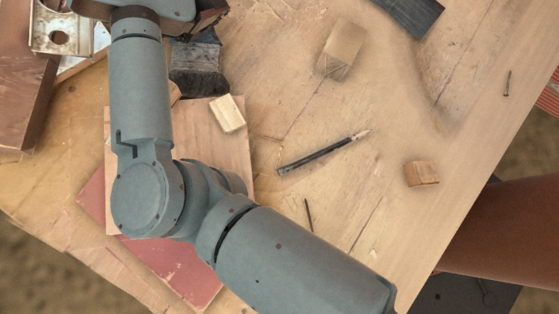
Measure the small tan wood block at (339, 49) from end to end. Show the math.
Real size ≈ 7.0 cm
Endpoints: (327, 76), (353, 23)
Apparent size = √((353 − 327)² + (76 − 23)²) = 59 px
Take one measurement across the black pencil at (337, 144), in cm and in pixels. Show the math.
Real size ≈ 12.6 cm
Endpoints: (277, 172), (371, 129)
Apparent size = √((371 − 277)² + (172 − 129)²) = 103 px
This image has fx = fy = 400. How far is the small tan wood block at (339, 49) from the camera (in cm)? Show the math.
Distance from the camera = focal length × real size ÷ apparent size = 400 × 7.0 ÷ 59 = 47.5 cm
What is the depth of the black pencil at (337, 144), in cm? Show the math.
Distance from the camera = focal length × real size ÷ apparent size = 400 × 12.6 ÷ 103 = 48.9 cm
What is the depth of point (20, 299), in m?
1.061
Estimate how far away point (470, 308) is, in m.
0.893
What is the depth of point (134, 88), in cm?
30.4
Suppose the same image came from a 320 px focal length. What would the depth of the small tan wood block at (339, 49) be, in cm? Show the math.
Distance from the camera = focal length × real size ÷ apparent size = 320 × 7.0 ÷ 59 = 38.0 cm
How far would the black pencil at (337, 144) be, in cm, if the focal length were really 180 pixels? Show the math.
Distance from the camera = focal length × real size ÷ apparent size = 180 × 12.6 ÷ 103 = 22.0 cm
